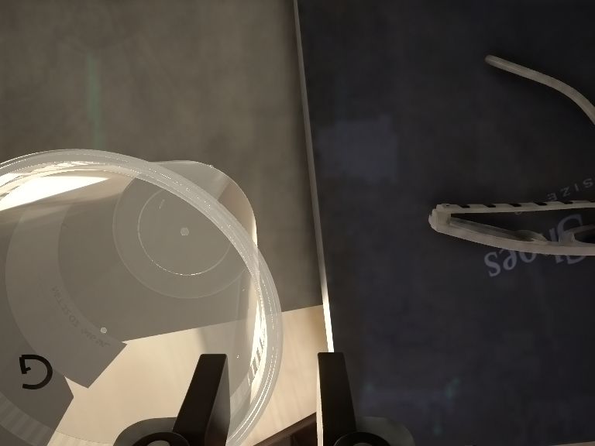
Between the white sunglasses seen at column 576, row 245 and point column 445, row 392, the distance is 11.3 centimetres.
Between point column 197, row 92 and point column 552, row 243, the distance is 19.8 centimetres.
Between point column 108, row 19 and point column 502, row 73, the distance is 20.8 centimetres.
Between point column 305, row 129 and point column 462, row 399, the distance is 17.9 centimetres.
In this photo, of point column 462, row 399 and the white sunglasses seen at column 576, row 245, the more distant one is point column 462, row 399.
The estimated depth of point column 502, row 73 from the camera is 25.1 centimetres.
